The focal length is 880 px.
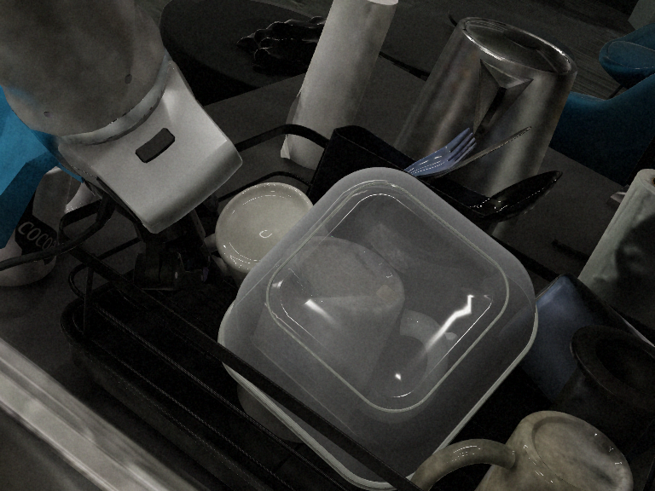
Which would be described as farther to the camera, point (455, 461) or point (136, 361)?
point (136, 361)

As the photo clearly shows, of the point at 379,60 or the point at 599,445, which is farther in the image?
the point at 379,60

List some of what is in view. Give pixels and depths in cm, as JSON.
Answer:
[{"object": "black dish rack", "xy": [234, 361], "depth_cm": 51.2}]

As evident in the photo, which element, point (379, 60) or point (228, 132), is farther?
point (379, 60)

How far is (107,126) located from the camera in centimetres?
44.8

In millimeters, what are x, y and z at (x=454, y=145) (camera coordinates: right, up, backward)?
(107, 84, -739)

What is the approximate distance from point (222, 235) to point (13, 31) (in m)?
0.255

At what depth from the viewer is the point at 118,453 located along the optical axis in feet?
1.912

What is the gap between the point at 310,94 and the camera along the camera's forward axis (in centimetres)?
96.1

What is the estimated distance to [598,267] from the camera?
76.3 cm

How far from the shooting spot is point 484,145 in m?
0.801

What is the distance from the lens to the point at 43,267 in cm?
69.6

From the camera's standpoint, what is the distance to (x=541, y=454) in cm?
49.9

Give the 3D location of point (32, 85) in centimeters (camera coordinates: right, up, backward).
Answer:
(-13.9, 7.5, -41.4)

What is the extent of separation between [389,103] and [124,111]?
2.706ft

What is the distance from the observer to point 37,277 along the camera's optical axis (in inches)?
27.42

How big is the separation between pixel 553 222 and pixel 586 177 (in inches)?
7.44

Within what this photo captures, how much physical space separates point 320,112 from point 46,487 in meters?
0.516
